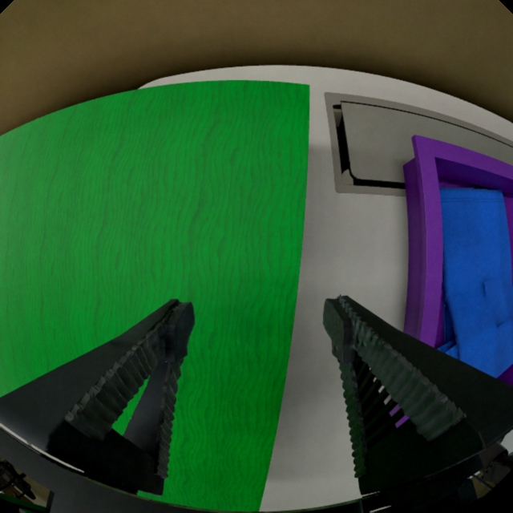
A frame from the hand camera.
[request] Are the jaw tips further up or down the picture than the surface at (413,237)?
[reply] down
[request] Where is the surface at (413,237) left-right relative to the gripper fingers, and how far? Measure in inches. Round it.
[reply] 7 inches to the right
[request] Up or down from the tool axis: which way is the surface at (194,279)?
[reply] down
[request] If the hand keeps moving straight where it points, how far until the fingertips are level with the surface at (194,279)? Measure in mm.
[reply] 57 millimeters
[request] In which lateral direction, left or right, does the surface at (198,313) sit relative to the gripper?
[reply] left
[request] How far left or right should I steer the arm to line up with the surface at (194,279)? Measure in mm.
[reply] 42 millimeters to the left
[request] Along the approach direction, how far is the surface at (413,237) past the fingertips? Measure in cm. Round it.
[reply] 14 centimeters
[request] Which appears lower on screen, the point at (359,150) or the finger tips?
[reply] the finger tips
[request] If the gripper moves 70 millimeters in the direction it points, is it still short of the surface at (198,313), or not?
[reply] no
